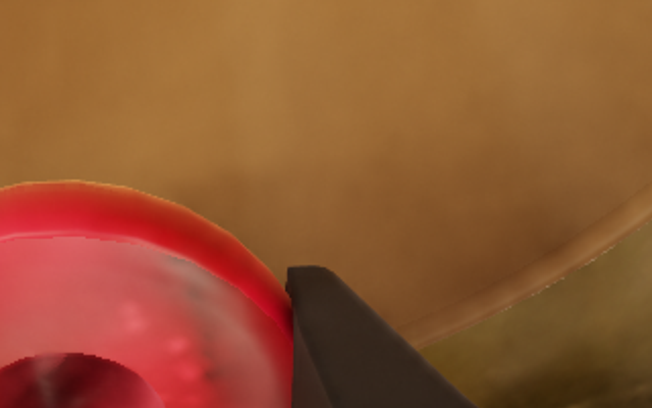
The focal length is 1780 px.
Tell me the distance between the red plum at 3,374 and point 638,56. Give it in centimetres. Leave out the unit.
6.7

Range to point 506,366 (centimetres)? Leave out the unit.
26.2

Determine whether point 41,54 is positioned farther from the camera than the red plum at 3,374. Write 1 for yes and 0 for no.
1

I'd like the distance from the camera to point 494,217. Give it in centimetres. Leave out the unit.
16.2

